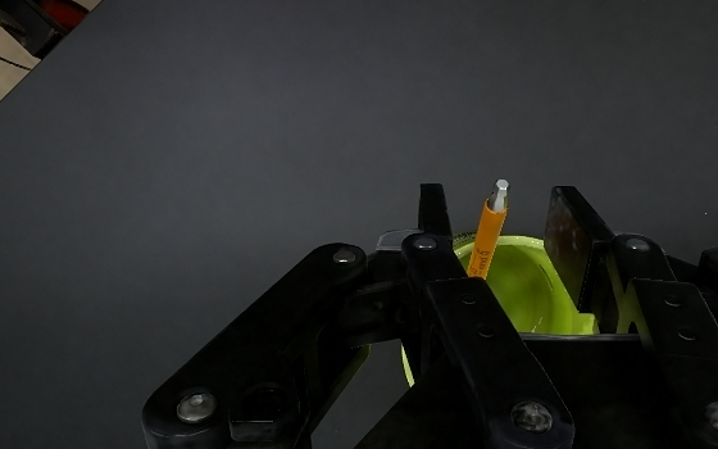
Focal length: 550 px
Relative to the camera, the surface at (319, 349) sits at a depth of 12 centimeters.
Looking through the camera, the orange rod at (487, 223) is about 18 centimeters away.
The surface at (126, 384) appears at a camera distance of 32 centimeters.
